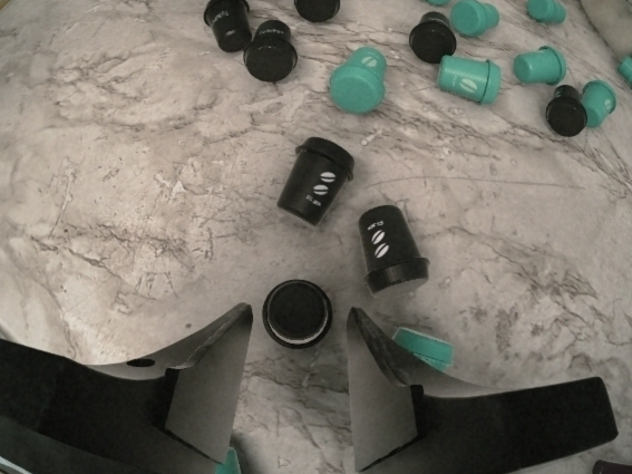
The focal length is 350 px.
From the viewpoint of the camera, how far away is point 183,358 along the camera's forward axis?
3.15 inches

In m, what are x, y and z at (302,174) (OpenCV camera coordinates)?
(-0.007, -0.032, 0.175)

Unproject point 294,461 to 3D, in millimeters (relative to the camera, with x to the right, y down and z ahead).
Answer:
(-11, 123, 162)

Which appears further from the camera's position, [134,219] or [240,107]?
[240,107]

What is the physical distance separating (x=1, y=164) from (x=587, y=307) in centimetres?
47.5

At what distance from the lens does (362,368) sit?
105 millimetres

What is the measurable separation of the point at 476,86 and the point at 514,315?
15.5 cm

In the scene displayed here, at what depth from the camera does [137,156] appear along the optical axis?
0.674 ft

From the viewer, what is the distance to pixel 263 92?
0.729ft

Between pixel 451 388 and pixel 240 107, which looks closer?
pixel 451 388

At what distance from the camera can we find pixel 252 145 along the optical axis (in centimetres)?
21.0

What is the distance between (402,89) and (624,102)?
0.288 m

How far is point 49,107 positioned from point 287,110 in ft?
0.675

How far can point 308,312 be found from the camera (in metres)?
0.142

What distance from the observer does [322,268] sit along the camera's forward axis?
19.2 centimetres

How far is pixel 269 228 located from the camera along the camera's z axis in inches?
7.74

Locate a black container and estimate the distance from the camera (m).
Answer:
[299, 318], 0.141 m

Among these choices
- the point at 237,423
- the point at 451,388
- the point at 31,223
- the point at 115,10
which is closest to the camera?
the point at 451,388

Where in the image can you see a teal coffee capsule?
[534, 66]
